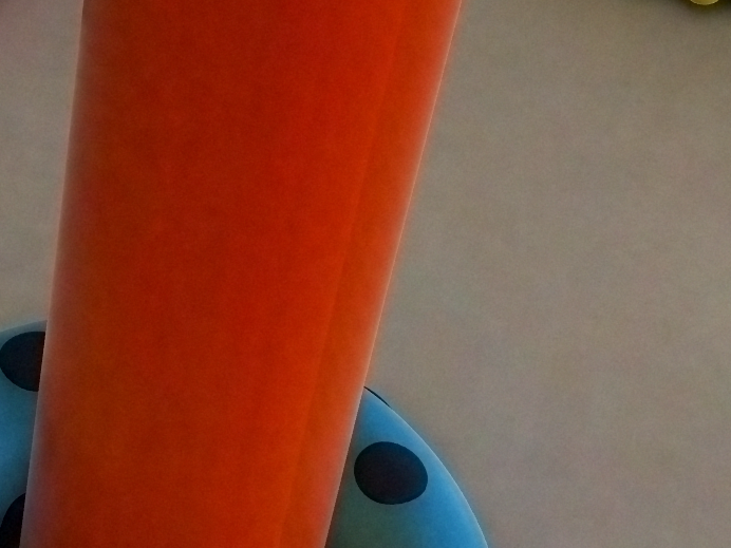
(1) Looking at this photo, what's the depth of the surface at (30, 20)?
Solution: 571 millimeters
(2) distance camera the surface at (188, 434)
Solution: 386 millimeters
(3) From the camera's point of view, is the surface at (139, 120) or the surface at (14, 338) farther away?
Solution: The surface at (14, 338)
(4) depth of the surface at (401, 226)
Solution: 377 millimeters
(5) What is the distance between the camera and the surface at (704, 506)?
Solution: 524 millimeters
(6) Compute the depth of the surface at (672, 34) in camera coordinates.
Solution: 588 millimeters
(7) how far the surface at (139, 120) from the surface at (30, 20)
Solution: 223 millimeters
